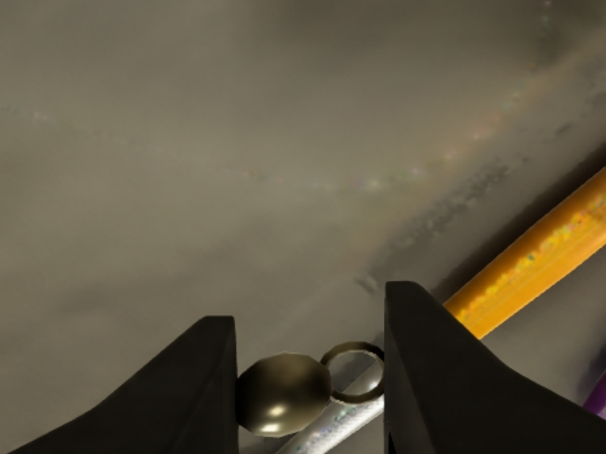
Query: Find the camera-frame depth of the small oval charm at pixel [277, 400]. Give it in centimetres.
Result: 15.9 centimetres.
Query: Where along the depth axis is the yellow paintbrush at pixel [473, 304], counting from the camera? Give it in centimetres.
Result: 25.5 centimetres.
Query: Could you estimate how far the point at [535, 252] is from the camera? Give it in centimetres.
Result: 25.0 centimetres.
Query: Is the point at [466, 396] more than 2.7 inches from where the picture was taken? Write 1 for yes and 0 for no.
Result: 1
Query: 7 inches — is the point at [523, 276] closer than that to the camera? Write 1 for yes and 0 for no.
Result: 0
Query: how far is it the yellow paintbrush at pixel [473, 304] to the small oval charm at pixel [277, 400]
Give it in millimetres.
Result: 99 millimetres.
